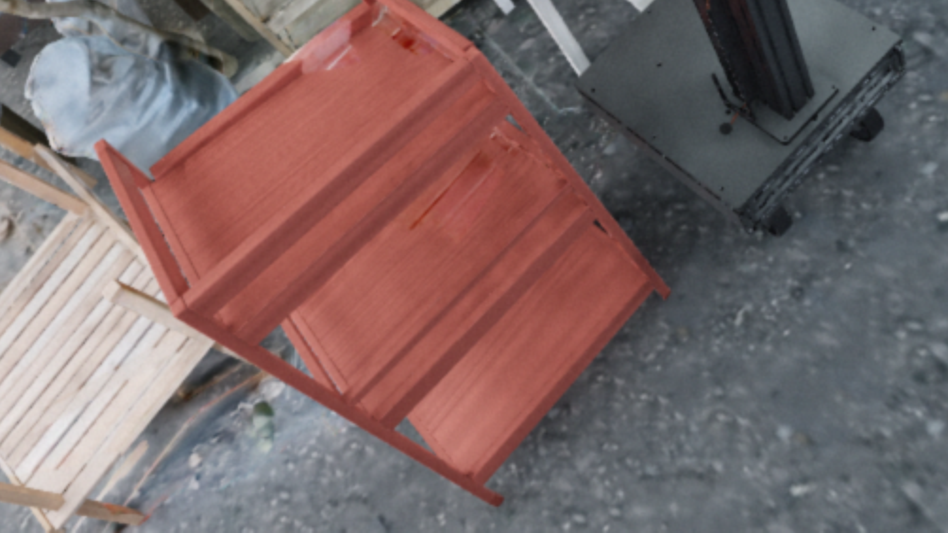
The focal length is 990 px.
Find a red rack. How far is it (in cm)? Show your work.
Position in the image: (314, 231)
Edge pixels: (249, 362), (541, 130)
Size in the image = sqrt((541 - 249)^2 + (362 - 130)^2) = 373 px
True size: about 64.2 cm
Distance = focal length * true size / size in the image = 990 * 64.2 / 373 = 170.4 cm
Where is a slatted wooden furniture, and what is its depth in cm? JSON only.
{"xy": [82, 346], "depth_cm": 271.4}
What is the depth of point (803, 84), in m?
2.025
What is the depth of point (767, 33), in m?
1.832
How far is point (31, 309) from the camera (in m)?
2.860
